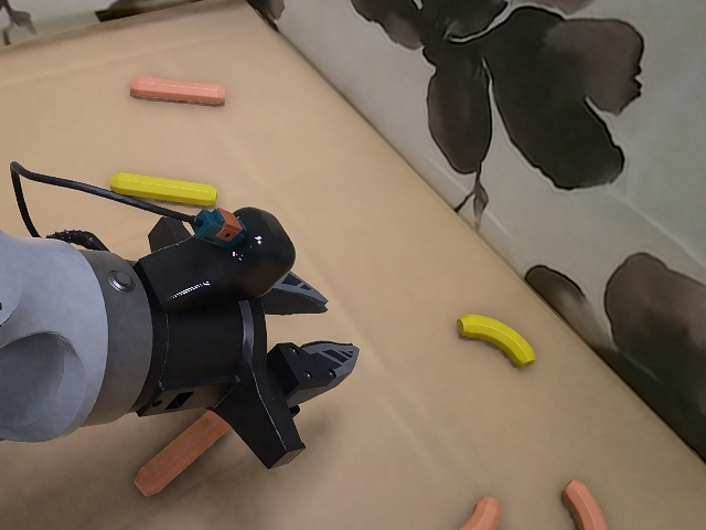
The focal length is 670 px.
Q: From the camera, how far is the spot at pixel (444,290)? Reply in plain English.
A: About 22.1 inches.
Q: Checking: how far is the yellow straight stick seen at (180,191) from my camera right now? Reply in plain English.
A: It's roughly 21.6 inches from the lens.
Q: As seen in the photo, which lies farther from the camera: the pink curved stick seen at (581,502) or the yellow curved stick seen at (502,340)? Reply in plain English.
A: My answer is the yellow curved stick.
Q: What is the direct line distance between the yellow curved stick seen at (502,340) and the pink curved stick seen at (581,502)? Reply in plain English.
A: My estimate is 5.1 inches.
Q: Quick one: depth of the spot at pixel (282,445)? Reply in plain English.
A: About 12.1 inches.
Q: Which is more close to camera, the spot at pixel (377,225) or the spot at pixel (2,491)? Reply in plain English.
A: It's the spot at pixel (2,491).
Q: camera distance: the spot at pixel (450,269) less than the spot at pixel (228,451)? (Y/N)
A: N.
